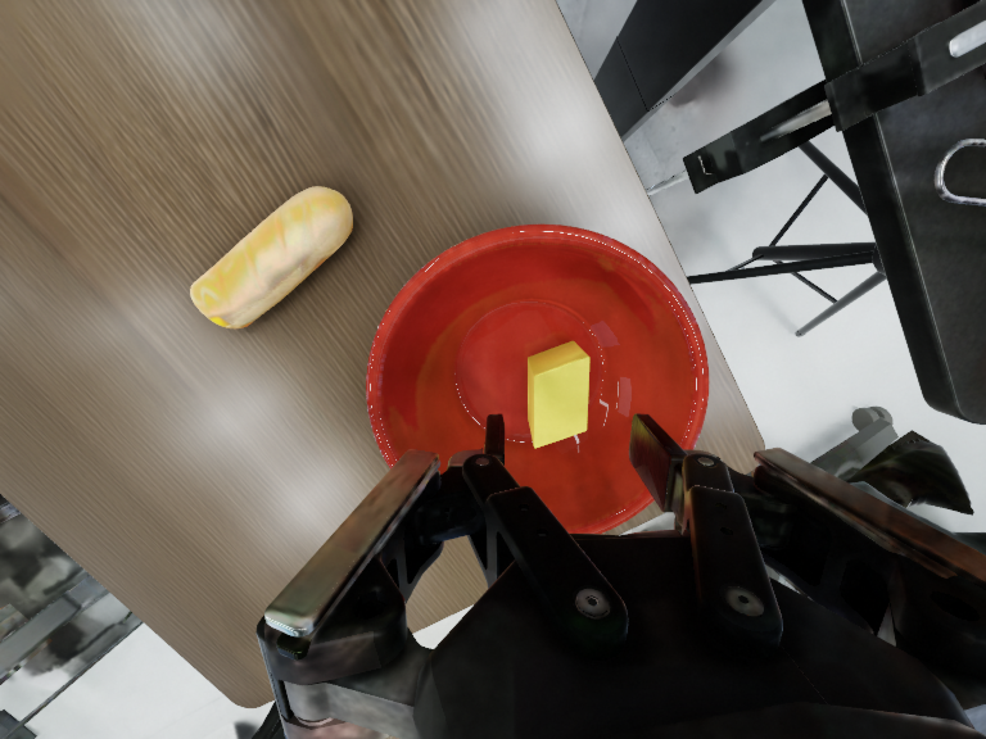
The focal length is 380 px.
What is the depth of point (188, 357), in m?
0.230
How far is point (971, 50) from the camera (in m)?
0.111
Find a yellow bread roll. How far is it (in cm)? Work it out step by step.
Position in the image: (301, 240)
Edges: (207, 318), (344, 196)
Size in pixels = sqrt((344 - 207)^2 + (318 - 196)^2) = 183 px
Real size: about 9.6 cm
Depth = focal length * real size / size in pixels = 380 * 9.6 / 183 = 19.9 cm
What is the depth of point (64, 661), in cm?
122.4
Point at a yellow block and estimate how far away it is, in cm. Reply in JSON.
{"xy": [548, 379], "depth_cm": 18.6}
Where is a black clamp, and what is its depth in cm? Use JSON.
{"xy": [957, 53], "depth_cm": 11.0}
